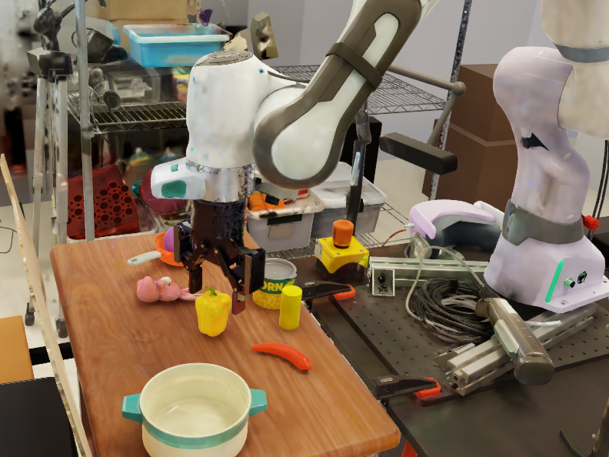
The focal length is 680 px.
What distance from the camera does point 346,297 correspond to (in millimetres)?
1173

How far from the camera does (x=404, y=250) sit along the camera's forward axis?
54.17 inches

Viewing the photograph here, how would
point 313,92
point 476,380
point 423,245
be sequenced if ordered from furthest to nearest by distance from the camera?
point 423,245
point 476,380
point 313,92

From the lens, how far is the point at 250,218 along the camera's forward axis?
239.2cm

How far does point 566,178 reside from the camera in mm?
1019

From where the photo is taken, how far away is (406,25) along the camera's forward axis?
2.394ft

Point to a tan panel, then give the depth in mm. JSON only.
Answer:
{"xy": [85, 454], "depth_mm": 682}

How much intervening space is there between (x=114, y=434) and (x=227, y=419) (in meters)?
0.131

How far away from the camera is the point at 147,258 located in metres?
1.091

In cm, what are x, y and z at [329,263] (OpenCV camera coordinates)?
(4.5, 6.2, 121.8)

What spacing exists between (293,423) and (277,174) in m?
0.311

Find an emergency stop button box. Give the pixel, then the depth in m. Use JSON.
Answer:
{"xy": [340, 248], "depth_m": 1.235}

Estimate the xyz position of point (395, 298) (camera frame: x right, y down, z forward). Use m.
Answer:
(0.159, 0.122, 1.187)

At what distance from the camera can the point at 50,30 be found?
1.821 metres

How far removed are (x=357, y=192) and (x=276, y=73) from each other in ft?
1.679

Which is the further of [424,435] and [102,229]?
[102,229]

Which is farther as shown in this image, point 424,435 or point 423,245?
point 423,245

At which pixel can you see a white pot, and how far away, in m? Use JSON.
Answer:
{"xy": [180, 425], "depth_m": 0.818}

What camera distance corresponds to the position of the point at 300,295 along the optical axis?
99.5 centimetres

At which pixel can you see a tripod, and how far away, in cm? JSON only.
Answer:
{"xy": [48, 64], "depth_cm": 184.2}

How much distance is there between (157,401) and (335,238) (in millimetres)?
505

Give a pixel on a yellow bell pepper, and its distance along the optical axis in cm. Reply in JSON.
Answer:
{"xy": [214, 303], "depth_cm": 95.5}
